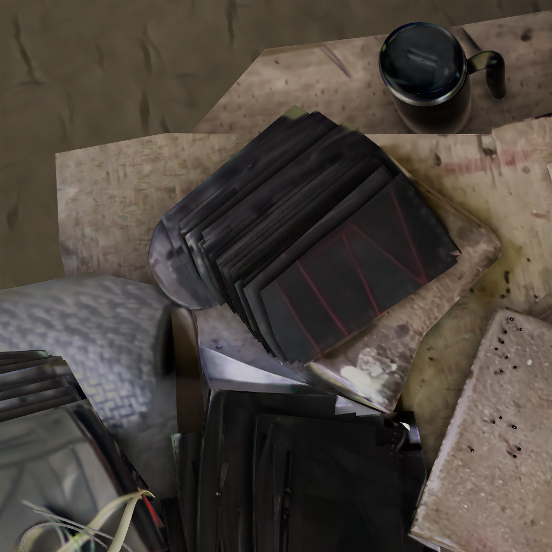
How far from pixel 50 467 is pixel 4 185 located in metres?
1.149

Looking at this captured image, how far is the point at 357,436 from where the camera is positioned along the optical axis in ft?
5.661

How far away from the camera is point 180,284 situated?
180.9 centimetres

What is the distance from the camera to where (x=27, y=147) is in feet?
8.808

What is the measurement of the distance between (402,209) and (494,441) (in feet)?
0.829

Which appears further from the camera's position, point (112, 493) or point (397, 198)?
point (397, 198)

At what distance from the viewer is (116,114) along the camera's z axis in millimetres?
2687

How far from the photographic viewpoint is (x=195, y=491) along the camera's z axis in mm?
1672

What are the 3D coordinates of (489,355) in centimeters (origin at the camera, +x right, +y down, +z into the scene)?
(21.2, 7.9, 175.2)

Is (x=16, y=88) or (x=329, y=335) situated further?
(x=16, y=88)

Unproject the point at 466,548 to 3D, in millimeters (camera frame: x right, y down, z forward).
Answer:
(182, 260, 1685)

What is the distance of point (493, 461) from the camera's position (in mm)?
1712

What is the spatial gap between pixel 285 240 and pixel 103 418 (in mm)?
255

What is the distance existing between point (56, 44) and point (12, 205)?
0.271 meters

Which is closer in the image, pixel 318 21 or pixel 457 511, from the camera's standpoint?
pixel 457 511

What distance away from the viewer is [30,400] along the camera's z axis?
1610 millimetres

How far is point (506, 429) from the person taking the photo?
5.649 ft

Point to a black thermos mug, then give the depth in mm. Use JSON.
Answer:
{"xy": [443, 121], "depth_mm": 1959}
